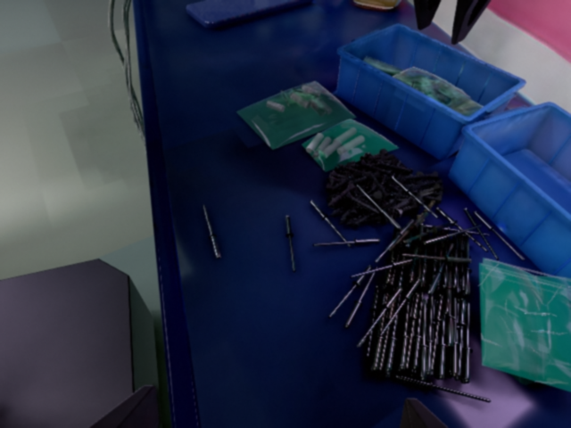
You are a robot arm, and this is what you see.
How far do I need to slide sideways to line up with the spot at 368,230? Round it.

right by 6 cm

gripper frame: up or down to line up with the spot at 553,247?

down

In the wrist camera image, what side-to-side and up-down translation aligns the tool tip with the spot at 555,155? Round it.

right by 22 cm, up by 3 cm

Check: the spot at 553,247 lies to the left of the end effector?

no

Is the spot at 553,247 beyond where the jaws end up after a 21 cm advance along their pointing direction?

no

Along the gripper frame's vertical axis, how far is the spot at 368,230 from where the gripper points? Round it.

down by 2 cm

